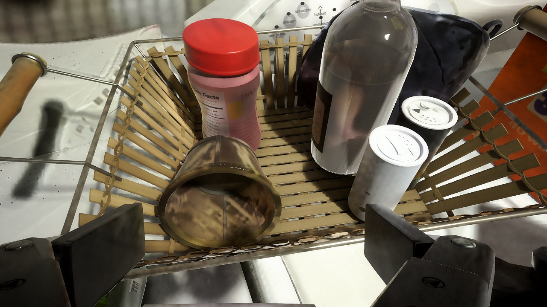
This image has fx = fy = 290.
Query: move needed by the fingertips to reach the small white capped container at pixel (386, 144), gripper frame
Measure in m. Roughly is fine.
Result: 0.09 m to the right; 0.03 m up; 0.09 m forward
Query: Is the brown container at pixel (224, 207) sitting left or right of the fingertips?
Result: Left
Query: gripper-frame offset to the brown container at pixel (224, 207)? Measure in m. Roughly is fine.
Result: 0.04 m to the left; 0.04 m down; 0.14 m forward
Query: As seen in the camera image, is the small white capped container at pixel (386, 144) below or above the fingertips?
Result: Above
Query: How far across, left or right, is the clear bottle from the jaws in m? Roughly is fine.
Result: 0.07 m to the right
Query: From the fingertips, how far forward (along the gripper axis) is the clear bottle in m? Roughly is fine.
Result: About 0.09 m
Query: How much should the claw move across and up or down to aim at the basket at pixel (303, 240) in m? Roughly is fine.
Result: 0.02 m to the right; 0.03 m down
